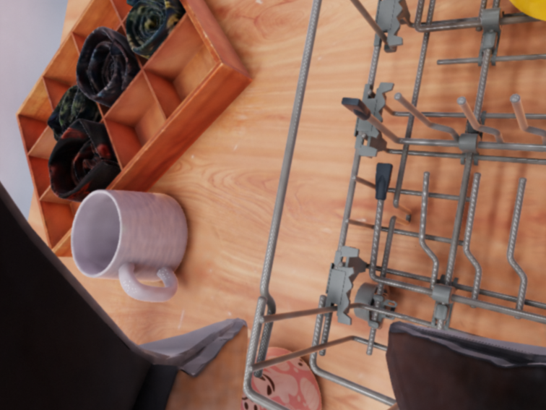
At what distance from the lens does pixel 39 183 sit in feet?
1.972

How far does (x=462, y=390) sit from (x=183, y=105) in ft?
1.339

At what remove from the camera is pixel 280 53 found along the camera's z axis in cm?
43.5

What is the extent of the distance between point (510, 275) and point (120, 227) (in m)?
0.336

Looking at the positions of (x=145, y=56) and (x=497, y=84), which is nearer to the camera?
(x=497, y=84)

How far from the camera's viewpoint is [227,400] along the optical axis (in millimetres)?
74

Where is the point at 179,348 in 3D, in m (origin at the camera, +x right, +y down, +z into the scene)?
(-0.013, 0.019, 0.057)

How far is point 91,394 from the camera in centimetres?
2.6

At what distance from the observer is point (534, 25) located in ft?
1.002

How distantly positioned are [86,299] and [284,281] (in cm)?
38.3

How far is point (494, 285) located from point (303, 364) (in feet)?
0.548

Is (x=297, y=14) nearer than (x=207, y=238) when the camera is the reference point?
Yes

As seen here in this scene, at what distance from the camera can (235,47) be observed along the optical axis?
18.59 inches

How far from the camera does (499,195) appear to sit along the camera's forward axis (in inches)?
12.03

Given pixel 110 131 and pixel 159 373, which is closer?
pixel 159 373

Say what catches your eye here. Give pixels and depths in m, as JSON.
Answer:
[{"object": "grey wire dish rack", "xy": [337, 290], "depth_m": 0.277}, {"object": "light purple cup", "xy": [156, 228], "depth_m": 0.443}, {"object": "brown wooden compartment box", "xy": [181, 65], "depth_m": 0.503}, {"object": "black rolled cloth", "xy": [101, 68], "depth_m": 0.536}]

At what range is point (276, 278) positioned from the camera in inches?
16.01

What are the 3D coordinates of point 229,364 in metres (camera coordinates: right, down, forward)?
(-0.008, 0.028, 0.075)
